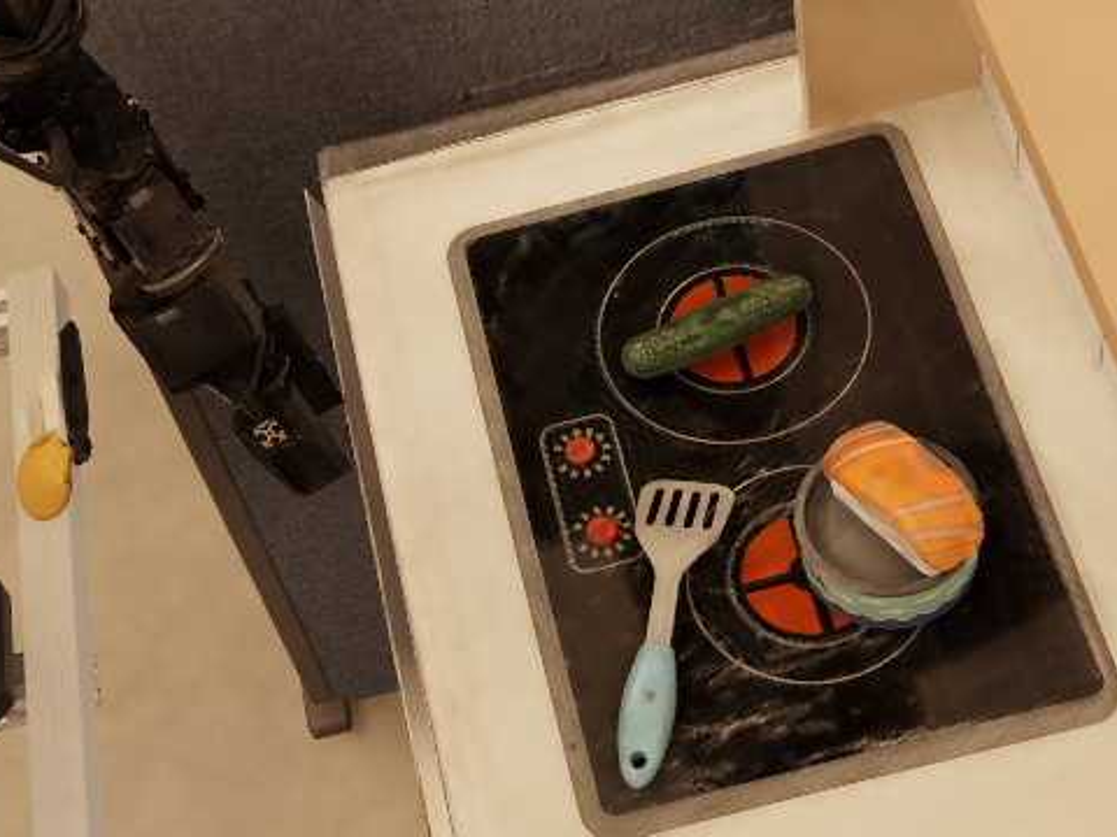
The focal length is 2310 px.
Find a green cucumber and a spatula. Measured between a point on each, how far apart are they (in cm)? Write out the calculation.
Green cucumber: pixel (641, 359), depth ≈ 89.6 cm
Spatula: pixel (643, 687), depth ≈ 82.7 cm
Gap in the image plane ≈ 11.9 cm
Depth gap = 89.6 - 82.7 = 6.9 cm
Straight-line distance = √(gap in the image plane² + depth gap²) = √(11.9² + 6.9²) = 13.8 cm
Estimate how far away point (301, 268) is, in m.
1.266
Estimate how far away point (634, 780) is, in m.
0.816
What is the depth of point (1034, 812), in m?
0.791
